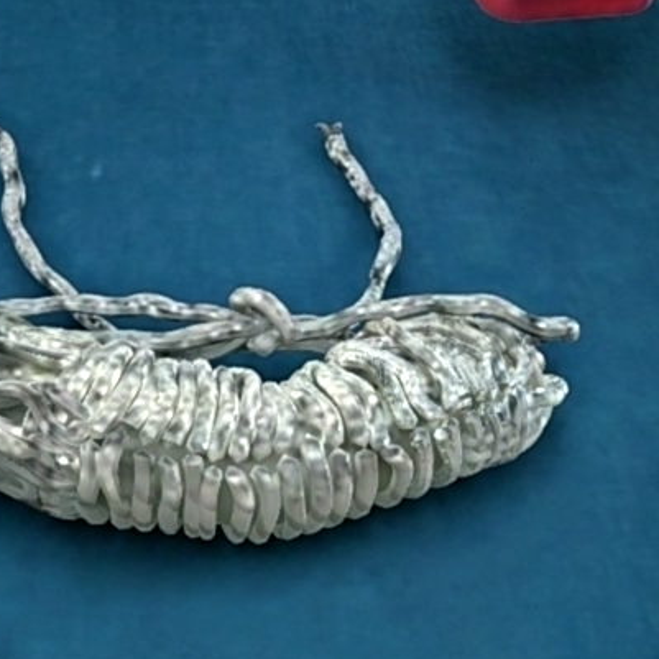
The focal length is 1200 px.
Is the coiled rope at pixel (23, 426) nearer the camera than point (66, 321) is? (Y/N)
Y.

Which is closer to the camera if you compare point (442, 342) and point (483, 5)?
Point (442, 342).

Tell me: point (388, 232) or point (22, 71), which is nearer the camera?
Point (388, 232).

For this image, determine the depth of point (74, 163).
14.3 inches.

